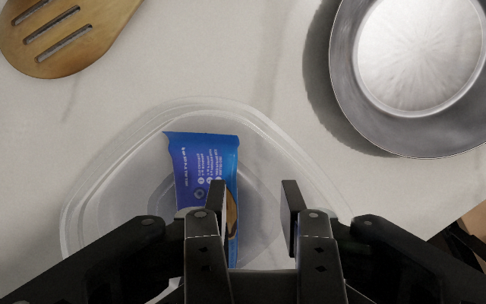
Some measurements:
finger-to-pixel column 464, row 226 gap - 44 cm
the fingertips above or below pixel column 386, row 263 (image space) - Above
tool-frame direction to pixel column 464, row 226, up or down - Down
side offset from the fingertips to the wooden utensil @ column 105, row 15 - Left by 9 cm
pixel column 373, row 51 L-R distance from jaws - Right by 8 cm
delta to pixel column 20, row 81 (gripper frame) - Left by 16 cm; up by 5 cm; forward by 8 cm
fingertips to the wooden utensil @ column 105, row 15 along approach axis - 7 cm
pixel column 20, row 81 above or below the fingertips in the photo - Above
